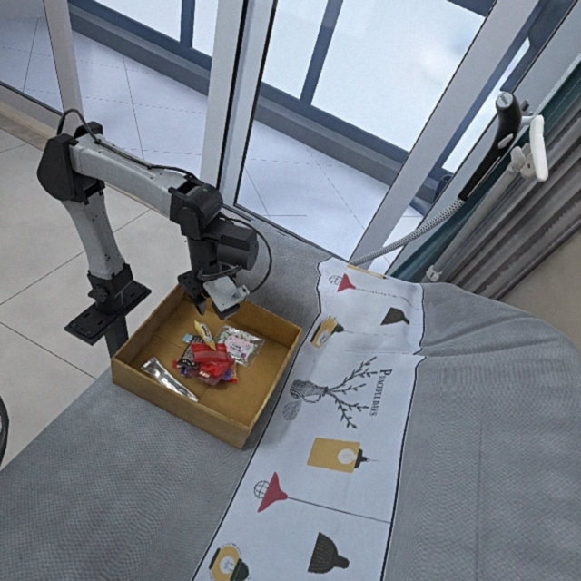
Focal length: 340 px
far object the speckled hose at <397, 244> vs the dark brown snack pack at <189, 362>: speckled hose
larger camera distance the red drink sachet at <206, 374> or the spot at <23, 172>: spot at <23, 172>
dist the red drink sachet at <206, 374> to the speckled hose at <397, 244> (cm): 73.5
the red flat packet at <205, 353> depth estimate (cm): 78.0
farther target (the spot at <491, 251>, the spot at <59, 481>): spot at <491, 251>
